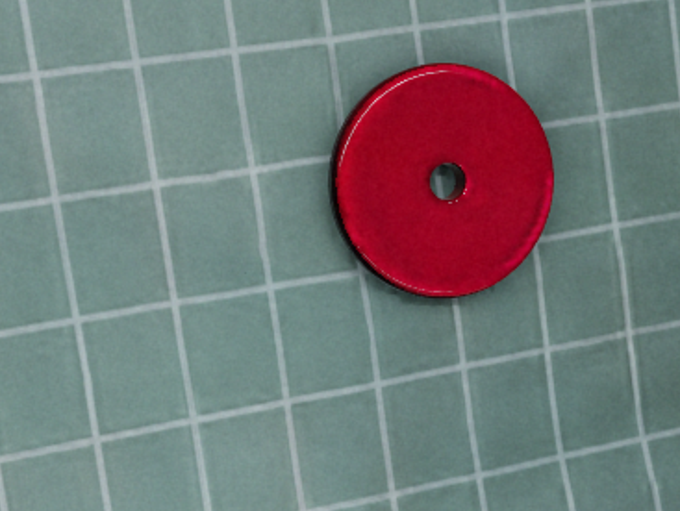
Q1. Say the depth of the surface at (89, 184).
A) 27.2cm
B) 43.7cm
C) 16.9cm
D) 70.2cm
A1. B

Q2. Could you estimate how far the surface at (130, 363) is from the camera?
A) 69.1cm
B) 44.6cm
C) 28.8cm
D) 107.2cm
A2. B

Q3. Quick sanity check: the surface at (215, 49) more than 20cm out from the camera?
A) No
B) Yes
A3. B

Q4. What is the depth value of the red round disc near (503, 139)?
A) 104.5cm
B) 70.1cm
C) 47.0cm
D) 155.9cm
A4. C

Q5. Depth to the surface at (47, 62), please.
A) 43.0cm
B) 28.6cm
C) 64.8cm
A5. A

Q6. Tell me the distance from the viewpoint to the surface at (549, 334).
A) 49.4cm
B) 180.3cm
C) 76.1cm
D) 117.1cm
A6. A

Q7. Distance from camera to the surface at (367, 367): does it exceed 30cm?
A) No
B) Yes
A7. B

